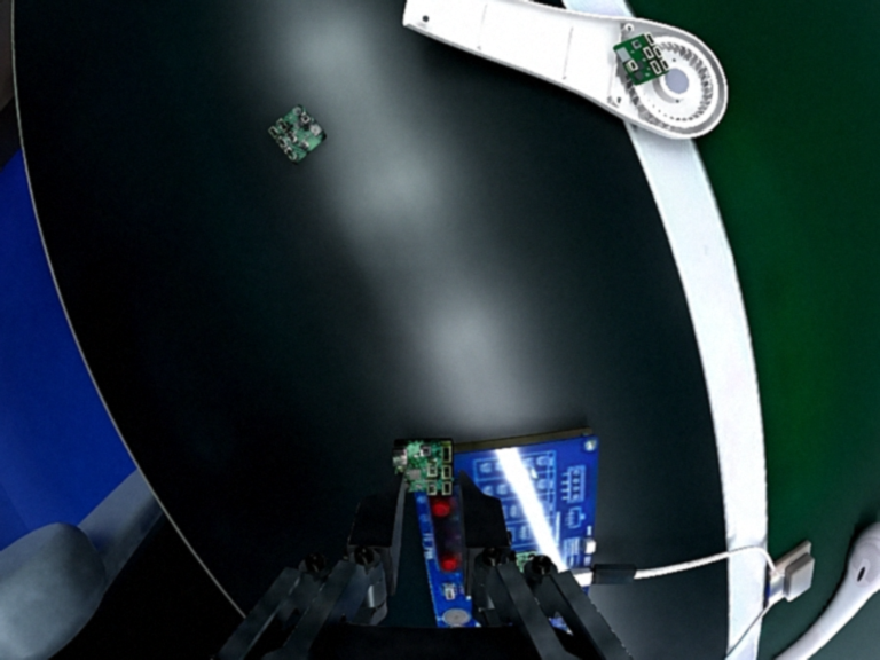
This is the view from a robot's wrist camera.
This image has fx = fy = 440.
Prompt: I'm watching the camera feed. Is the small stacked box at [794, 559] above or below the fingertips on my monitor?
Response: below

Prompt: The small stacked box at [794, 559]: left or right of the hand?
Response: right

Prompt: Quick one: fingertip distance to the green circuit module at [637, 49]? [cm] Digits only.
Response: 22.7

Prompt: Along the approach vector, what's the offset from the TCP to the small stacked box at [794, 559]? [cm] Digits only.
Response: 5.4

